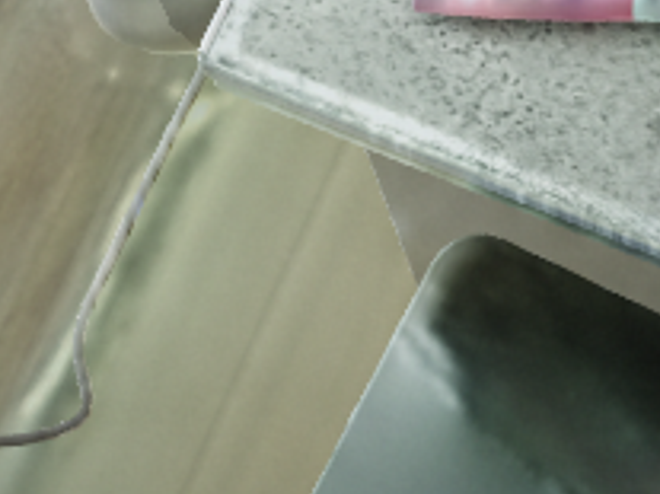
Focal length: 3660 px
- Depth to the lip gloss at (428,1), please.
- about 1.37 m
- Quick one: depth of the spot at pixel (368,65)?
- about 1.38 m
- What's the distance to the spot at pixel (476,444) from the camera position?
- about 1.45 m
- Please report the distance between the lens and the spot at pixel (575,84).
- about 1.37 m
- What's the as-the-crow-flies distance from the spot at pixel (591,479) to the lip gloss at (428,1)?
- about 0.21 m
